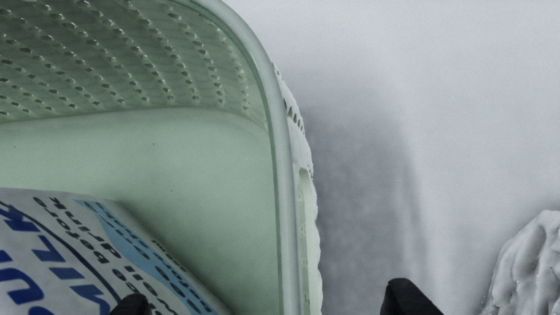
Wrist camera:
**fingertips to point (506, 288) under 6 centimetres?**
no

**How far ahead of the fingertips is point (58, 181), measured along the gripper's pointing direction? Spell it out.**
eleven centimetres

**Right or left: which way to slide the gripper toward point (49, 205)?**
left

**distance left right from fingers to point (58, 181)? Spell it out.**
seven centimetres left

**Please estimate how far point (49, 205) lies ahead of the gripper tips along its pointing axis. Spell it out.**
six centimetres

